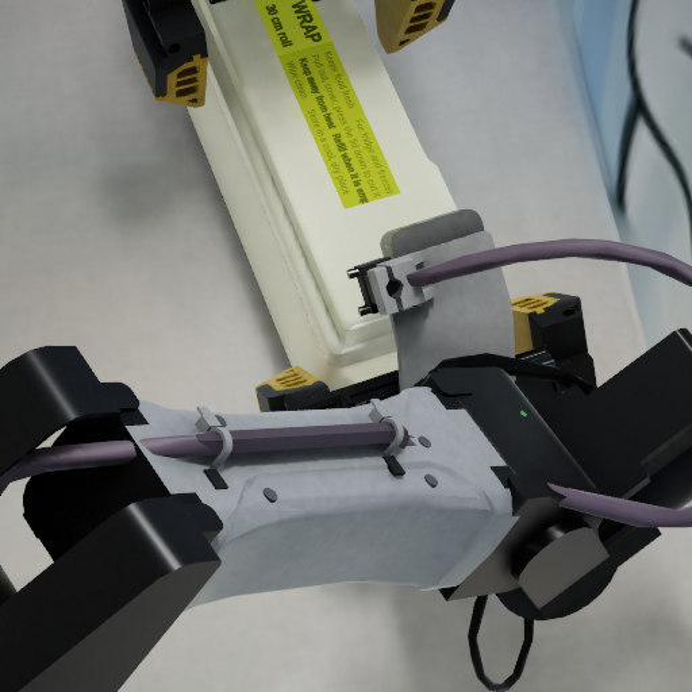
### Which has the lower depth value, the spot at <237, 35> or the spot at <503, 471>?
The spot at <503, 471>

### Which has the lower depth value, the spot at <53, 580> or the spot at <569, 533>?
The spot at <53, 580>

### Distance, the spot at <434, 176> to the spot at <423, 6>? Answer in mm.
85mm

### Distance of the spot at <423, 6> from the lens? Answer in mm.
1157mm

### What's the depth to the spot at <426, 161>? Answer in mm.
1142mm

